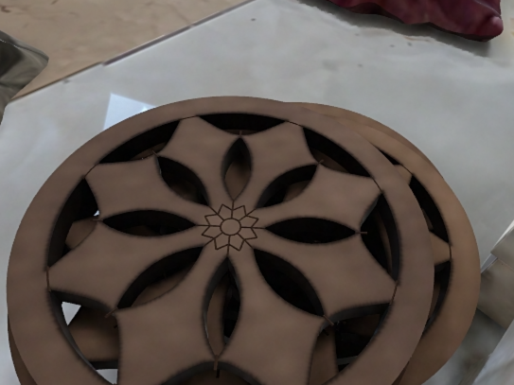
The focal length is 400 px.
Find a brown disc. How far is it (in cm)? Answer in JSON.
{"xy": [276, 358], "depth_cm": 10.9}
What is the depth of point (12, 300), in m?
0.11
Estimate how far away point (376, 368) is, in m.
0.11
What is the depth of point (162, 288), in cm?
12.8
